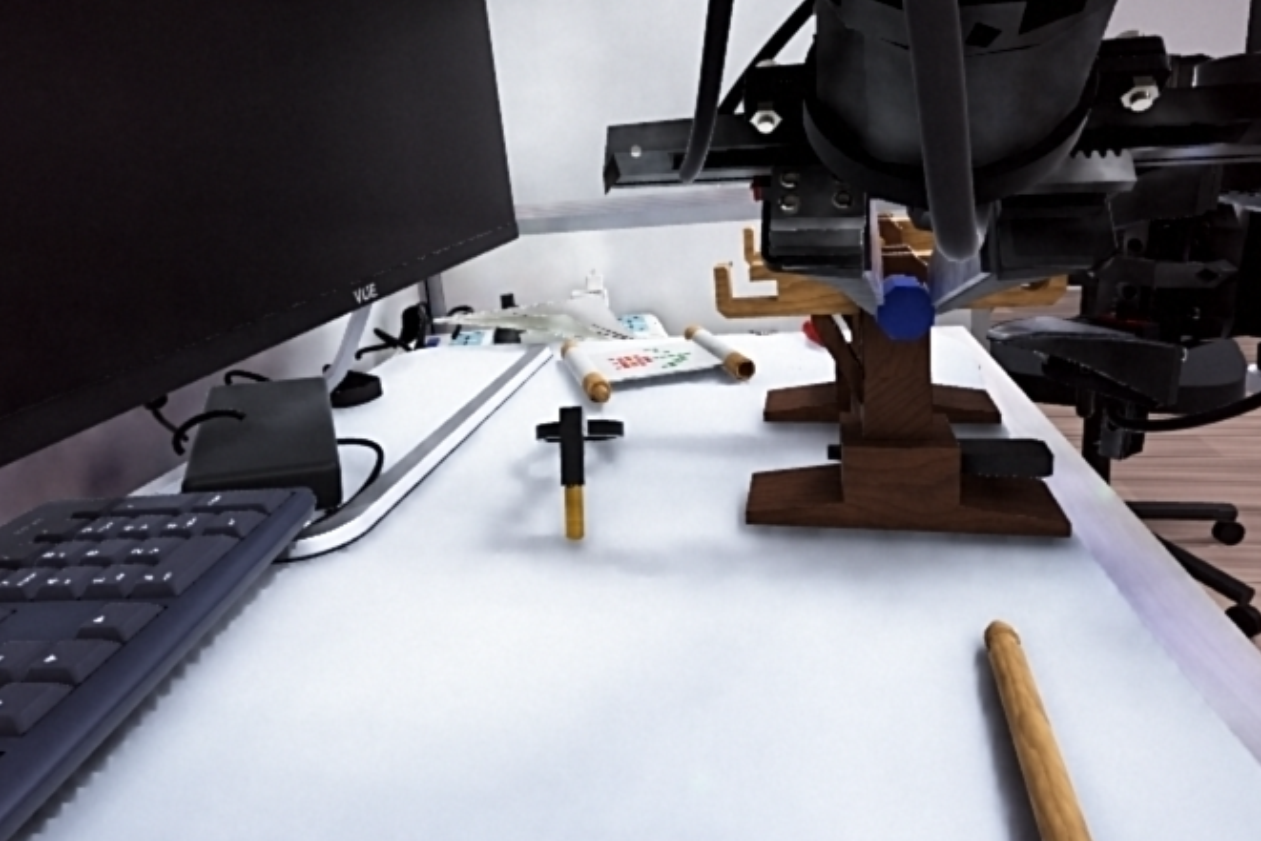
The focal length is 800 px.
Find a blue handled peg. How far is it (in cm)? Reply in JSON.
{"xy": [907, 321], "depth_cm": 26.3}
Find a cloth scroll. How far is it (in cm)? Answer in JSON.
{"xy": [590, 376], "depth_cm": 52.1}
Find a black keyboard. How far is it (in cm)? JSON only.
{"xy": [2, 683], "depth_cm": 23.2}
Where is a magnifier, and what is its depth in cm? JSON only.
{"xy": [571, 439], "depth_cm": 34.1}
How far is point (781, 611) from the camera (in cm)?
27.9
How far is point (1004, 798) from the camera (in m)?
0.196
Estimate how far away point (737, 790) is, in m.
0.205
